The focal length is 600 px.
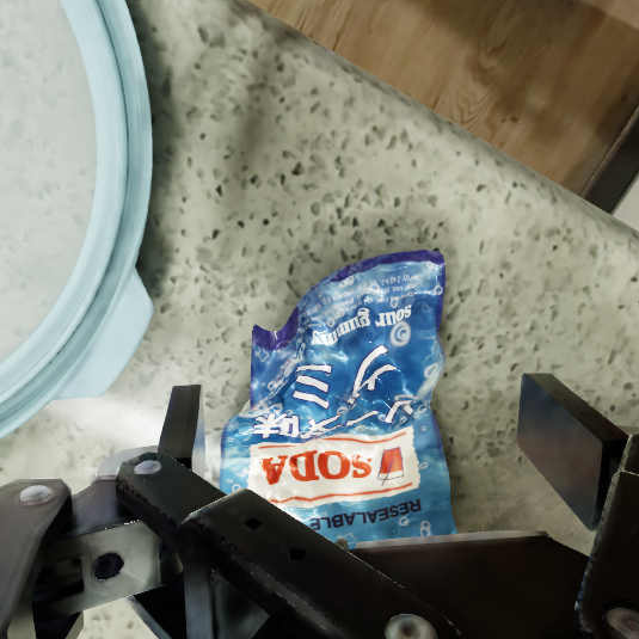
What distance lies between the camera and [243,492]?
95 mm

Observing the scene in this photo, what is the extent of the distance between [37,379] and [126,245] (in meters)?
0.054

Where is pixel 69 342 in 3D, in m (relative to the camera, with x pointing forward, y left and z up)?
(0.188, 0.080, -0.007)

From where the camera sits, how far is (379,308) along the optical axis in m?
0.193

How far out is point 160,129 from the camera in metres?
0.181

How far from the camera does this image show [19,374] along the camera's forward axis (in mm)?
190

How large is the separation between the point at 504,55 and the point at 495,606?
1086mm

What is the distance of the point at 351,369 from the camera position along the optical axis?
195mm

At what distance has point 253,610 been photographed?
0.317 ft

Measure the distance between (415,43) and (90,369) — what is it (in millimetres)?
964

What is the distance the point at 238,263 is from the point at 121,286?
3.9 centimetres

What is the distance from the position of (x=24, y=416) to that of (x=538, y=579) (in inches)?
6.15

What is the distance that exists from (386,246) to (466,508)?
0.351 ft

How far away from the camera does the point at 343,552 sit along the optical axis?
8.2 centimetres

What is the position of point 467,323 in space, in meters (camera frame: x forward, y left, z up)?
(0.212, -0.050, -0.001)

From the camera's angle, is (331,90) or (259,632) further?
(331,90)

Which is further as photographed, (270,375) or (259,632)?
(270,375)

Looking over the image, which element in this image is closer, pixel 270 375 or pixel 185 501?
pixel 185 501

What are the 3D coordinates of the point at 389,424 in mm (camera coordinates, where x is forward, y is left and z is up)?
(209, -23, -35)

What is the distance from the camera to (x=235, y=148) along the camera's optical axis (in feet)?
0.607

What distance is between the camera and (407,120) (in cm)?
19.0
